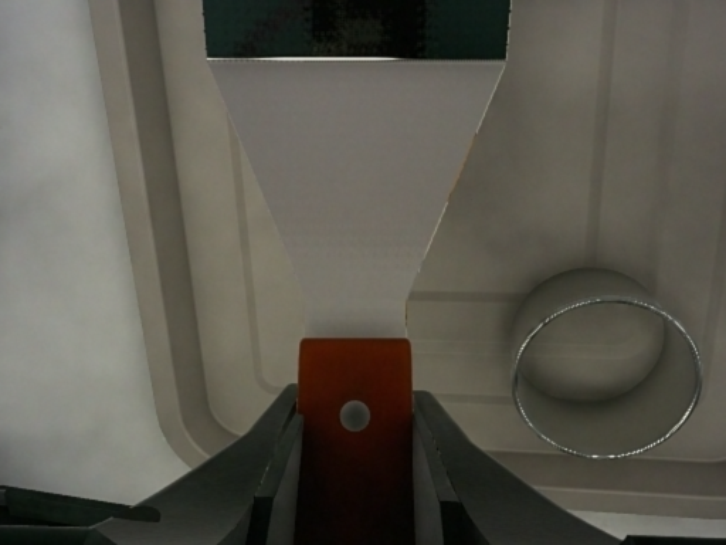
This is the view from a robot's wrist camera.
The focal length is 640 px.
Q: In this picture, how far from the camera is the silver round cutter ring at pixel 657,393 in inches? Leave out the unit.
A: 9.1
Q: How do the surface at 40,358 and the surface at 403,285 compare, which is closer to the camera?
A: surface at 403,285
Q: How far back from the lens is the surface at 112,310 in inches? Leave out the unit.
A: 10.7
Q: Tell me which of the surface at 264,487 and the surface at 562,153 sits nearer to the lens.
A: surface at 264,487
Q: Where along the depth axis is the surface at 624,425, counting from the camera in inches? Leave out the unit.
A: 9.0
